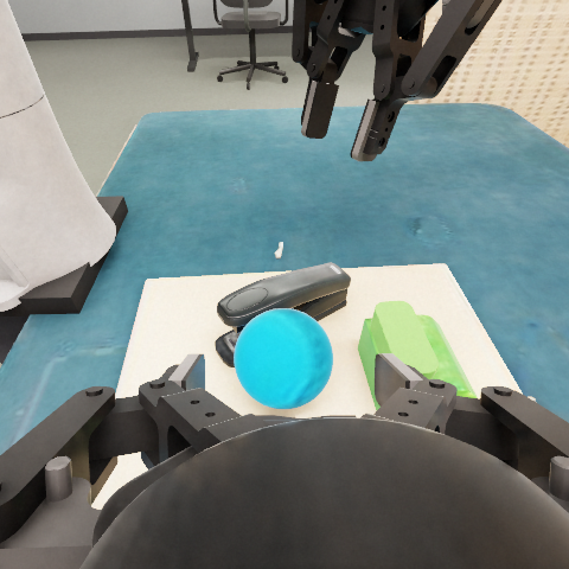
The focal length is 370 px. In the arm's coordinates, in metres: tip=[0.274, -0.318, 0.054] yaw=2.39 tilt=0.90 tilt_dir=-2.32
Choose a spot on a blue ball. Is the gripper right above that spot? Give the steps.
Blue ball: at (279, 356)
Going straight down, the gripper lands at: (286, 454)
Offset right in the picture ≈ -0.003 m
Offset up in the picture ≈ 0.034 m
Picture right, in the arm's axes = (cos(yaw), sin(yaw)) = (cos(2.39), sin(2.39)) = (-0.731, 0.683)
Picture up, in the arm's axes = (-sin(yaw), cos(yaw)) = (-0.683, -0.731)
Move = offset right × picture right + offset up × picture up = -0.003 × (-0.731, 0.683) + 0.034 × (-0.683, -0.731) = (-0.021, -0.027) m
Target = tip + move = (0.274, -0.318) + (-0.021, -0.027) = (0.253, -0.345) m
Length of the move = √((-0.021)² + (-0.027)²) = 0.034 m
Lined up (within 0.02 m)? 0.034 ≥ 0.02, so no
